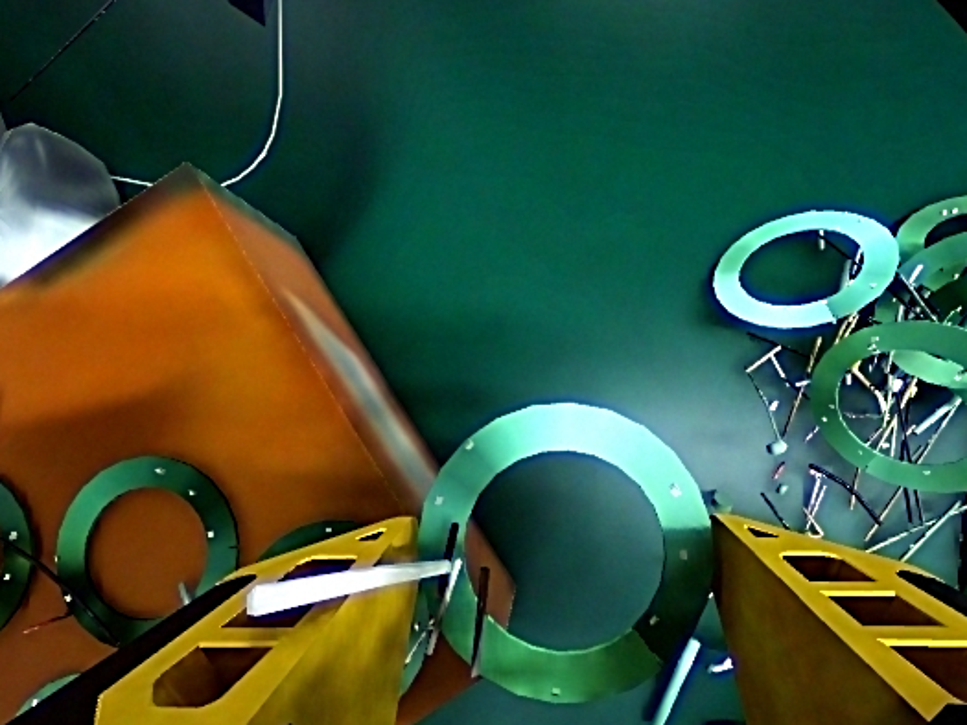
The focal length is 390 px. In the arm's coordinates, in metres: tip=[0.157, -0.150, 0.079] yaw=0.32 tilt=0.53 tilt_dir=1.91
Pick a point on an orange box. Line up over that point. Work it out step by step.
Orange box: pixel (140, 356)
Spot straight below the gripper: (557, 472)
Gap right in the picture: about -0.155 m
Gap up in the picture: about 0.053 m
Picture right, in the arm's axes = (cos(yaw), sin(yaw)) = (cos(0.32), sin(0.32)) = (0.949, 0.315)
Picture up, in the arm's axes = (-sin(yaw), cos(yaw)) = (-0.315, 0.949)
Move = gap right * picture right + gap up * picture up = -0.155 * (0.949, 0.315) + 0.053 * (-0.315, 0.949) = (-0.164, 0.001) m
New position = tip + move = (0.157, -0.150) + (-0.164, 0.001) = (-0.007, -0.149) m
Length of the move = sqrt((-0.164)^2 + 0.001^2) = 0.164 m
Lined up before the move (within 0.02 m)? 0.164 >= 0.02, so no
